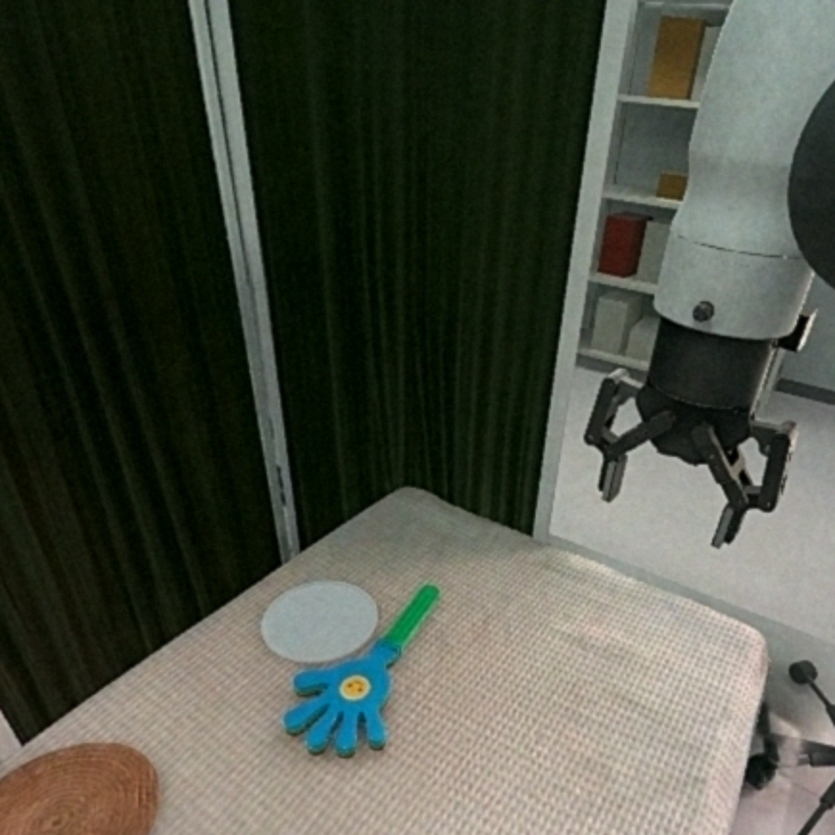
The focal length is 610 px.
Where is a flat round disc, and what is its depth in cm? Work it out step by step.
Position in the image: (292, 632)
Endpoints: (263, 621), (378, 621)
Size in pixels = 378 - 263 = 115 px
Real size ≈ 14.6 cm
Distance from the camera = focal length × real size / size in pixels = 610 × 14.6 / 115 = 77.4 cm
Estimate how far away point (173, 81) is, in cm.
67.6
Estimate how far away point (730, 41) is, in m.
0.303
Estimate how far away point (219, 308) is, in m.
0.824
